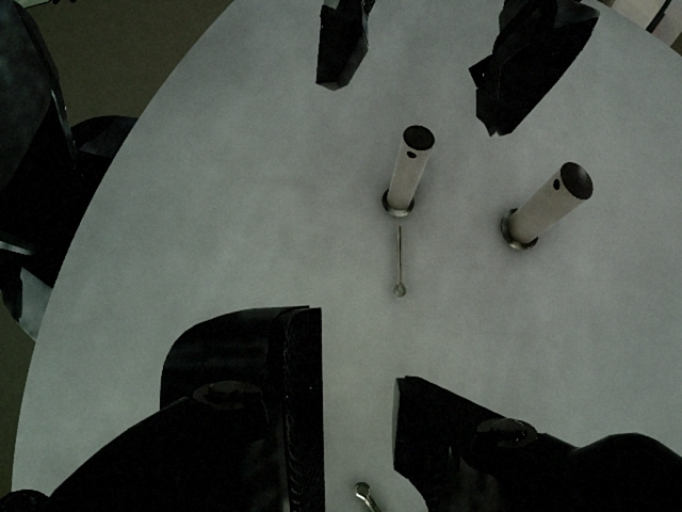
The side offset from the fingertips to the silver cotter pin at (401, 276) works out to 0.028 metres to the right.
The side offset from the fingertips to the metal pin at (564, 185) works out to 0.095 metres to the right.
The approach depth from the fingertips to pixel (261, 292) is about 0.091 metres.
Ignoring sideways offset, pixel (519, 162) is ahead of the fingertips along the tool axis by 0.118 metres.
